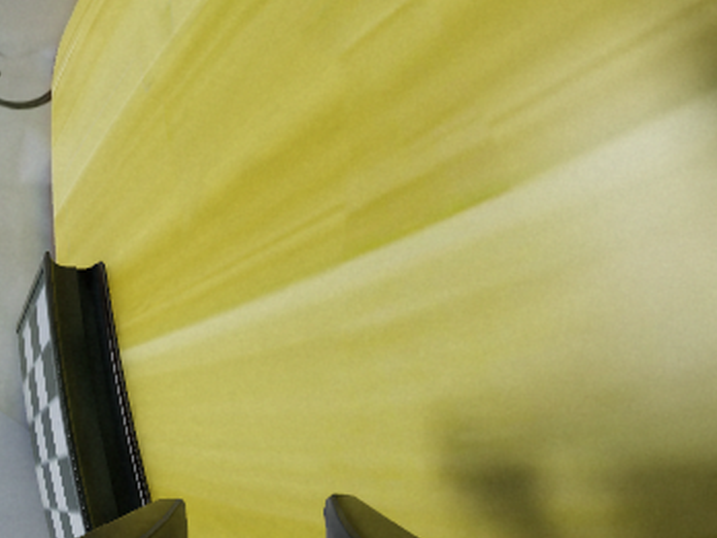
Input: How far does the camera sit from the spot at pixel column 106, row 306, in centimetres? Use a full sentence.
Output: Seen from the camera, the spot at pixel column 106, row 306 lies at a depth of 29.3 centimetres.
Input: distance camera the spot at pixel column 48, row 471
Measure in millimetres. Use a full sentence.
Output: The estimated depth of the spot at pixel column 48, row 471 from the camera is 304 millimetres.
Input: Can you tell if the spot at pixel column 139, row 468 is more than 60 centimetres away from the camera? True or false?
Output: false
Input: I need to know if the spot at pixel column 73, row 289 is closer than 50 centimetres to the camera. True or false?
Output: true
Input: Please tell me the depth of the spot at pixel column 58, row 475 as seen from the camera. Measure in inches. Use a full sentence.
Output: The spot at pixel column 58, row 475 sits 10.9 inches from the camera.
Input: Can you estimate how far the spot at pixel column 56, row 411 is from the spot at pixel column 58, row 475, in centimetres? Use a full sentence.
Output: The direct distance between the spot at pixel column 58, row 475 and the spot at pixel column 56, row 411 works out to 5.1 centimetres.
